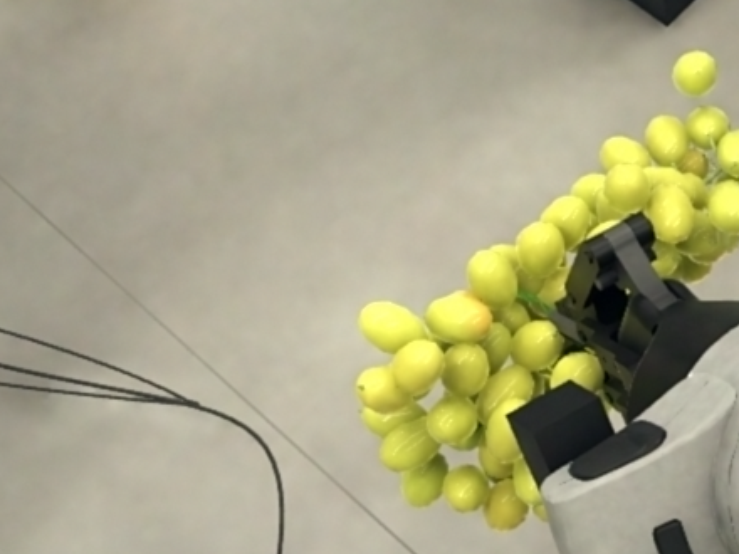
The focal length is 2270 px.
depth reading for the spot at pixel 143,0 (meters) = 2.13
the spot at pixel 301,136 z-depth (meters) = 2.03
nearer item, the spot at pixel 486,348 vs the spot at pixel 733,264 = spot at pixel 486,348
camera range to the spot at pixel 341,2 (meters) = 2.09
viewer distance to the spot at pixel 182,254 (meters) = 2.00
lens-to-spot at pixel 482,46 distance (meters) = 2.03
